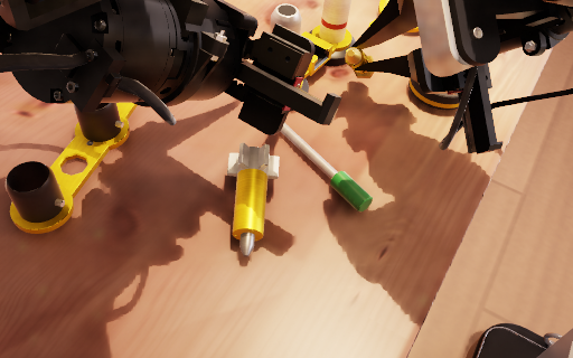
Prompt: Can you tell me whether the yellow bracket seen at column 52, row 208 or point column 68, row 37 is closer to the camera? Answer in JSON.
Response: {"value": "point column 68, row 37"}

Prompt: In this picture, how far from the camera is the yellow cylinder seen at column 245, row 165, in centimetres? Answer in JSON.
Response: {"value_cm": 34.7}

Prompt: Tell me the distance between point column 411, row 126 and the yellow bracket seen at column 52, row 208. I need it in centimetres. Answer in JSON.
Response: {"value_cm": 26.7}

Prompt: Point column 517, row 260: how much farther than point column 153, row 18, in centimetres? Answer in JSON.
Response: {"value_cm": 100.7}

